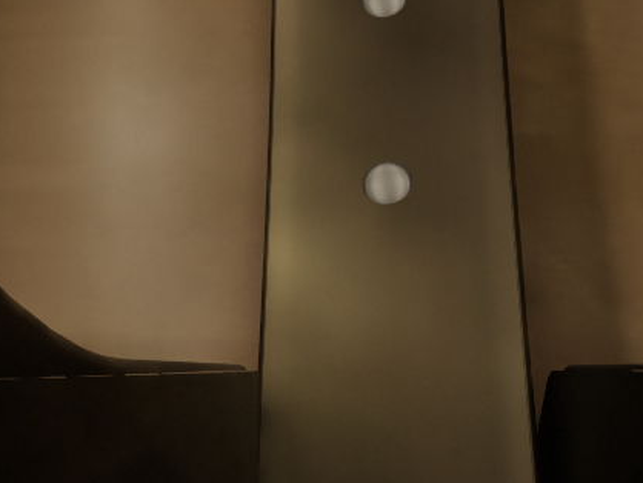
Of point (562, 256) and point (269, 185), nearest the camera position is point (269, 185).
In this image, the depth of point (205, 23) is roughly 5.7 in.
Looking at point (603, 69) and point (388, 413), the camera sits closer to point (388, 413).
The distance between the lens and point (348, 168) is 4.0 in.
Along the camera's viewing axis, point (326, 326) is 3.8 in out.
